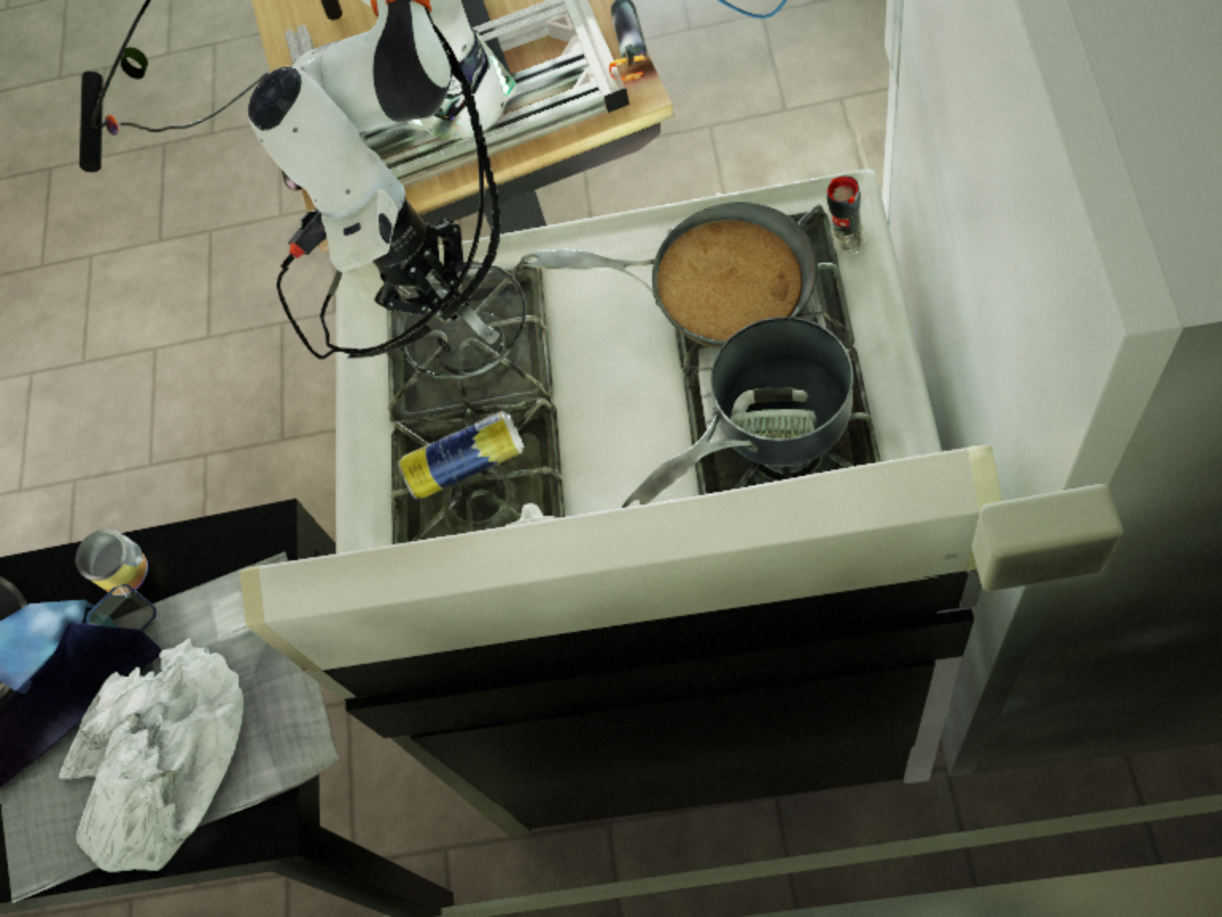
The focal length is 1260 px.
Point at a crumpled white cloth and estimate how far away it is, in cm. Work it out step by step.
Pixel: (137, 720)
Edge pixels: (95, 862), (202, 648)
Apparent size = √((202 − 95)² + (862 − 648)²) = 239 px
Actual size ≈ 29.8 cm
Depth = focal length × actual size ÷ apparent size = 1260 × 29.8 ÷ 239 = 157.1 cm
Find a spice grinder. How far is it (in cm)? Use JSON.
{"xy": [850, 228], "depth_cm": 159.3}
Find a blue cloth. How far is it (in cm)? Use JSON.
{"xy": [23, 628], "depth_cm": 176.2}
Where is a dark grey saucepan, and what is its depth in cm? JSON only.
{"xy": [753, 360], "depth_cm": 154.9}
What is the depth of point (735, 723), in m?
1.740
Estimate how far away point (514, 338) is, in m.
1.510
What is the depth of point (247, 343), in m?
2.874
